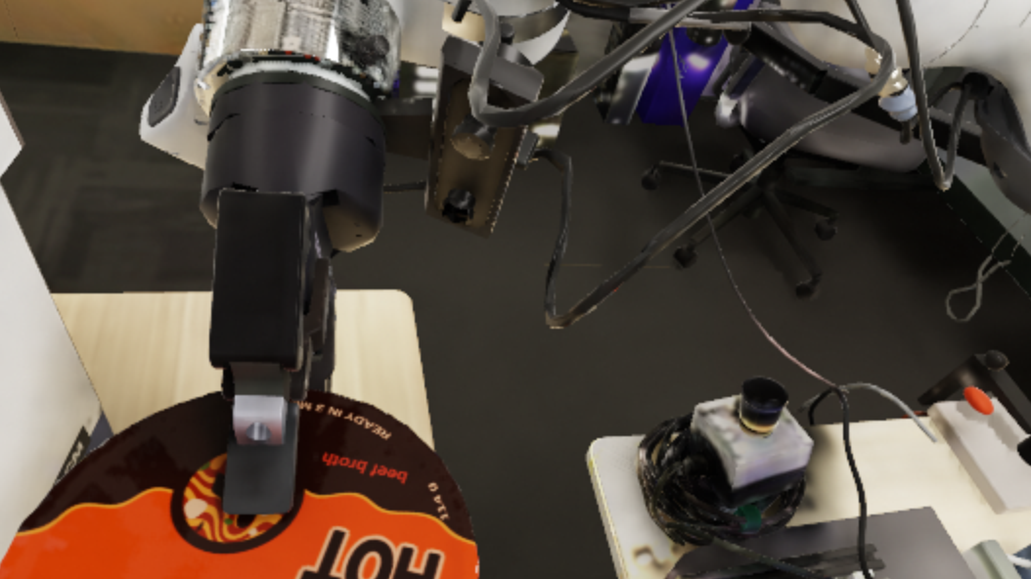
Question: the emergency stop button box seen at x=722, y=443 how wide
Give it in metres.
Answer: around 0.106 metres

